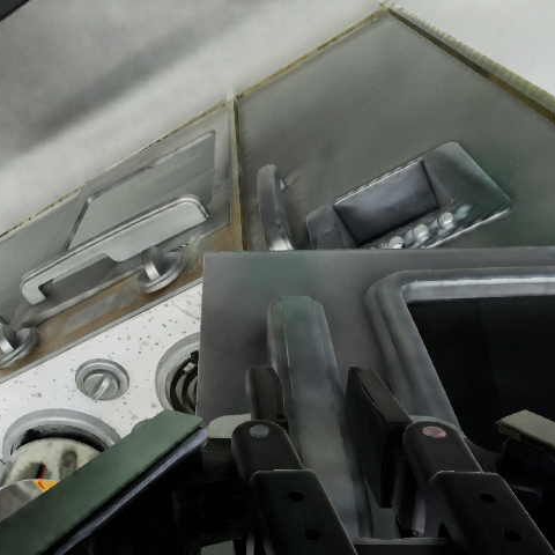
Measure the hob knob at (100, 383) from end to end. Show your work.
Actual size: about 3.6 cm
Endpoints: (84, 387), (118, 380)
Size in the image = sqrt((118 - 84)^2 + (387 - 380)^2) = 35 px
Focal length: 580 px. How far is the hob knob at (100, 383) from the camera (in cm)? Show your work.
Distance from the camera = focal length * actual size / size in the image = 580 * 3.6 / 35 = 59.7 cm
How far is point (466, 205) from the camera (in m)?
0.400
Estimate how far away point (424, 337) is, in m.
0.226
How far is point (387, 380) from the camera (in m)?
0.206
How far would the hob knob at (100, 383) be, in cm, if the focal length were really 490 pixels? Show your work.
Distance from the camera = focal length * actual size / size in the image = 490 * 3.6 / 35 = 50.4 cm
